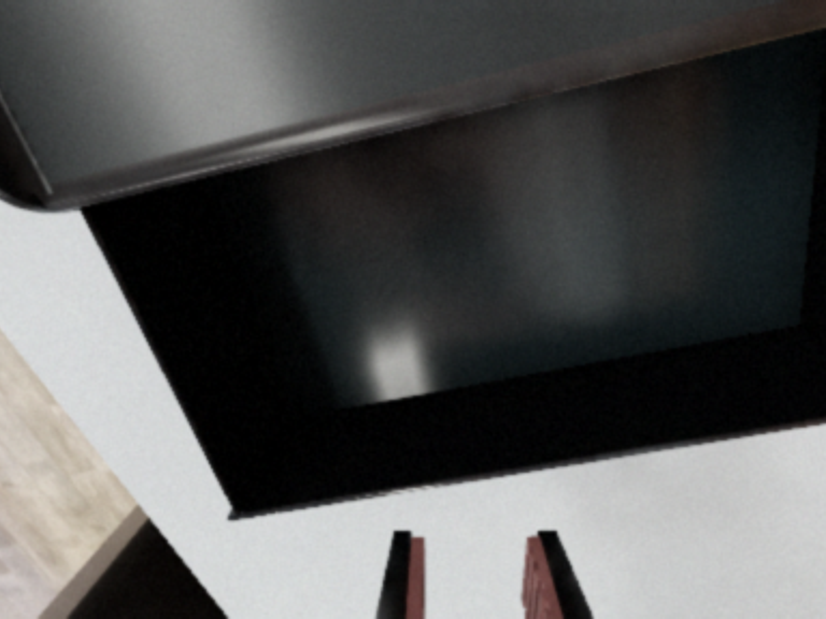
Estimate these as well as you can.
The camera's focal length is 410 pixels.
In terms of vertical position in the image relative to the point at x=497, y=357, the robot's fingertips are further down.
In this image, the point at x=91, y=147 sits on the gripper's left.
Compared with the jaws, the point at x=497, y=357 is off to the right.
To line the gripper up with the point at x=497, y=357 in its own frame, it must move 1.0 cm up.
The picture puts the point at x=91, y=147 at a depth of 9.2 cm.
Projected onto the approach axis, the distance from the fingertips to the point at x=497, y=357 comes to 9.5 cm.
